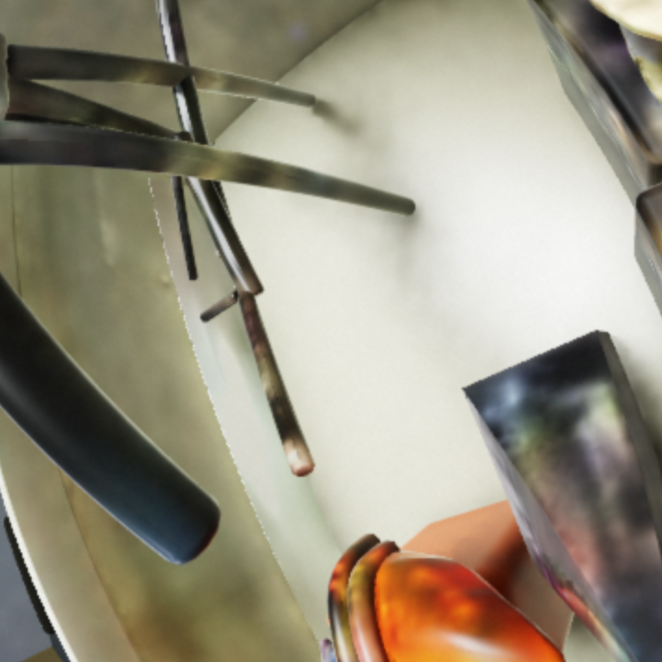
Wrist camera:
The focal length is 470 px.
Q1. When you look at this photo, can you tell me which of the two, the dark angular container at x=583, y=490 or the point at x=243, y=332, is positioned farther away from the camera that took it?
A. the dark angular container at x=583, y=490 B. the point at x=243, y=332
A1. B

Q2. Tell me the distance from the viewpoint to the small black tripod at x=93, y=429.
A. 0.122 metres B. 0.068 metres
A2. B

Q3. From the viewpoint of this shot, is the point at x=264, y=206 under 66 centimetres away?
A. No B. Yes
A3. B

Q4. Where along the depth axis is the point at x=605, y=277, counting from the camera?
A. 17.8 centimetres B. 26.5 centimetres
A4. A

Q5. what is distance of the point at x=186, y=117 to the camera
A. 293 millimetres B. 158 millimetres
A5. B

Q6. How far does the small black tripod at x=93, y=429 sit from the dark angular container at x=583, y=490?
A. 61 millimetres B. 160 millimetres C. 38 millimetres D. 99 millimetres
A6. D

